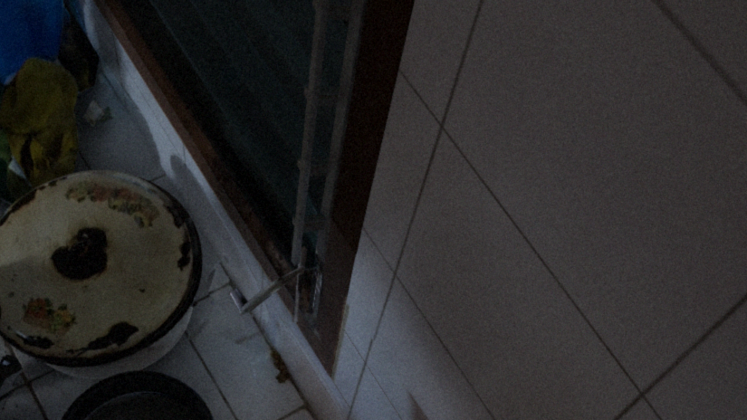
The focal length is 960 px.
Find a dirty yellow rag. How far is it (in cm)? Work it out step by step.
Location: (49, 136)
Opposite edges: (9, 146), (76, 95)
Size in the image = √((76 − 9)² + (146 − 95)²) = 84 px
Real size ≈ 11.5 cm
Distance from the camera = focal length × real size ÷ size in the image = 960 × 11.5 ÷ 84 = 131.4 cm
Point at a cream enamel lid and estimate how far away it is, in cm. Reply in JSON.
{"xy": [82, 283], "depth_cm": 112.3}
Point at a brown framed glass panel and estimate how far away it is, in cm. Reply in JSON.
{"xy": [301, 194], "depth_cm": 79.8}
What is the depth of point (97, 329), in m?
1.109
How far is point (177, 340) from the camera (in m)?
1.245
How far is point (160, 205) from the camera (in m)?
1.189
